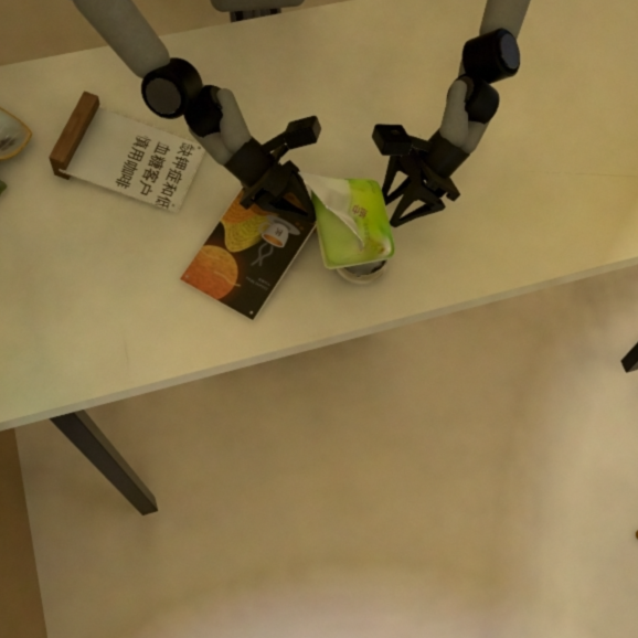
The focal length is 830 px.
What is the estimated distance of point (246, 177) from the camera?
3.772ft

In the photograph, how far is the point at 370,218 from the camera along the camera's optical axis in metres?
1.18

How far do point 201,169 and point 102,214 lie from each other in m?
0.17

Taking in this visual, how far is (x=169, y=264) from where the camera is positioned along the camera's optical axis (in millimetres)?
1274

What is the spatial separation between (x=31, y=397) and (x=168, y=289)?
0.24 metres

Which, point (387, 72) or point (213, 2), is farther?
point (213, 2)

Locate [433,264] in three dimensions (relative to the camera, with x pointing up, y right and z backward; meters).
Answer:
(0.083, 0.176, -1.277)

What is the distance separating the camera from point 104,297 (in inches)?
49.22

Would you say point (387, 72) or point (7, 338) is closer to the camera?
point (7, 338)

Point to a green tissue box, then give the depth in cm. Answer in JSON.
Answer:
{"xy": [359, 240], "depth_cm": 115.2}

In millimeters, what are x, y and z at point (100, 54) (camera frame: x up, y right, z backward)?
(430, -353, -1434)

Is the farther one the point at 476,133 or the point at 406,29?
the point at 406,29

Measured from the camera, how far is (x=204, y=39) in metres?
1.45

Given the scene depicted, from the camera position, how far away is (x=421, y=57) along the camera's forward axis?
1443 mm

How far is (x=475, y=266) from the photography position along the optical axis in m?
1.28

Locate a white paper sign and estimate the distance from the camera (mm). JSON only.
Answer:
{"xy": [109, 147], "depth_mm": 1331}

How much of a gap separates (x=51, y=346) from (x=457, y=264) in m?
0.60

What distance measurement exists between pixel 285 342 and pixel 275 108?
41.4cm

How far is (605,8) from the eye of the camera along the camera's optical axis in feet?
4.91
